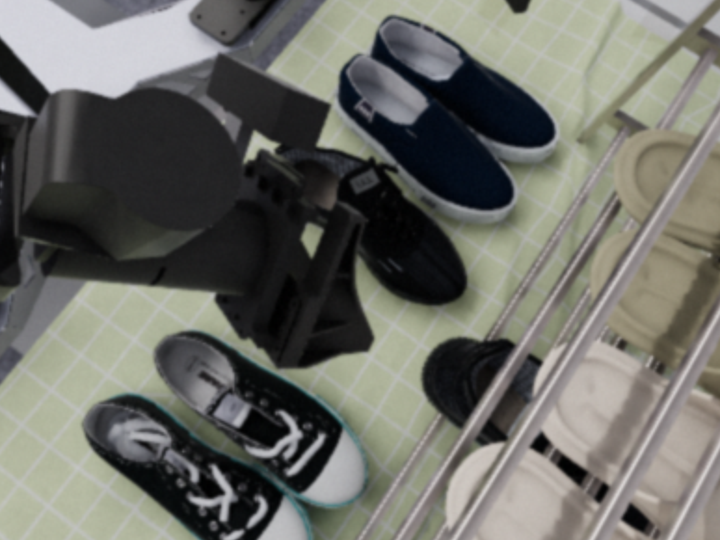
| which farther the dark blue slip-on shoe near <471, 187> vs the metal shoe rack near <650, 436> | The dark blue slip-on shoe |
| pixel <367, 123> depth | 66.5 cm |
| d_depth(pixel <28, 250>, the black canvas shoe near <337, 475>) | 11.4 cm |
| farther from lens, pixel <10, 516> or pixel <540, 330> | Pixel <10, 516> |
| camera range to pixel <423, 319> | 65.3 cm |
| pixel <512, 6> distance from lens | 46.0 cm |
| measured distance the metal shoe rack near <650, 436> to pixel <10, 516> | 62.4 cm |
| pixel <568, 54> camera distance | 75.0 cm |
